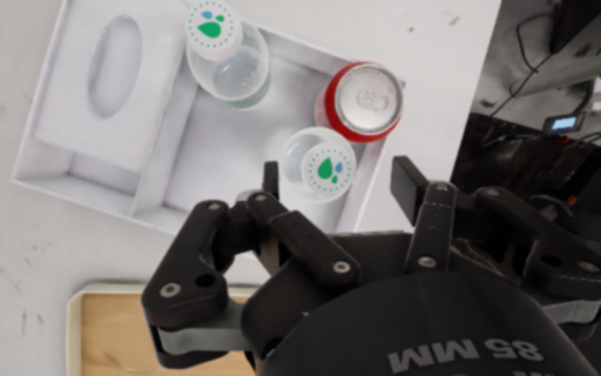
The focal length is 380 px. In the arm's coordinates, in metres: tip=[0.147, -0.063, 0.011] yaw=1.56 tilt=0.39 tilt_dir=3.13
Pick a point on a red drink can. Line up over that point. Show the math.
Red drink can: at (363, 118)
Spot straight below the gripper: (329, 169)
Gap right in the picture ≈ 0.038 m
Gap up in the picture ≈ 0.034 m
Picture right, in the arm's axes = (cos(yaw), sin(yaw)) = (cos(1.56), sin(1.56)) = (0.011, 1.000)
Picture up, in the arm's axes = (-sin(yaw), cos(yaw)) = (-1.000, 0.011)
Move = gap right × picture right + gap up × picture up = 0.038 × (0.011, 1.000) + 0.034 × (-1.000, 0.011) = (-0.034, 0.038) m
Target = tip + move = (0.147, -0.063) + (-0.034, 0.038) = (0.113, -0.025) m
Distance to move = √((-0.034)² + 0.038²) = 0.051 m
Already lined up (within 0.02 m)? 0.051 ≥ 0.02, so no
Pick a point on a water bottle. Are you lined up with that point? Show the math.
Water bottle: at (248, 80)
Spot straight below the gripper: (329, 169)
Gap right in the picture ≈ -0.050 m
Gap up in the picture ≈ 0.062 m
Picture right, in the arm's axes = (cos(yaw), sin(yaw)) = (cos(1.56), sin(1.56)) = (0.011, 1.000)
Picture up, in the arm's axes = (-sin(yaw), cos(yaw)) = (-1.000, 0.011)
Move = gap right × picture right + gap up × picture up = -0.050 × (0.011, 1.000) + 0.062 × (-1.000, 0.011) = (-0.063, -0.049) m
Target = tip + move = (0.147, -0.063) + (-0.063, -0.049) = (0.084, -0.112) m
Distance to move = √((-0.063)² + (-0.049)²) = 0.080 m
Lined up (within 0.02 m)? 0.080 ≥ 0.02, so no
